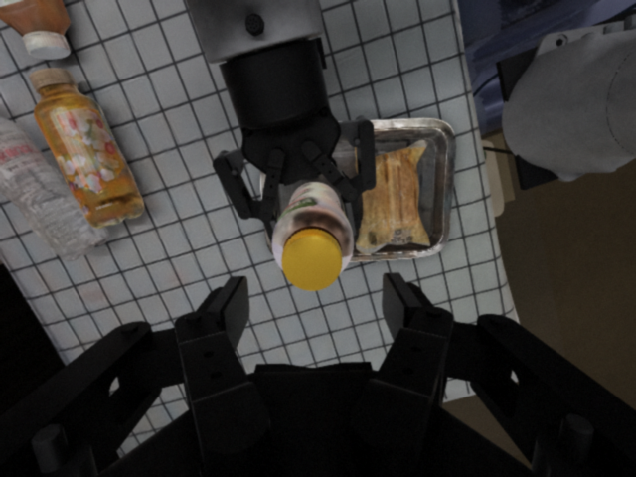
fingertips to the wrapped bread pack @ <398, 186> (inches): 11.5
in-plane offset from the gripper's centerline to the yellow drink bottle @ <65, 108> (inches; positive means right and up): [-11.0, 4.4]
the point at <614, 26> height off gripper centerline, wrist view (inches; count up as positive): 7.5
gripper-frame up/down to the point at <255, 47> (inches; use signs: + is up): 5.0
TCP lateral offset to the point at <255, 47> (inches; positive means right): -1.5
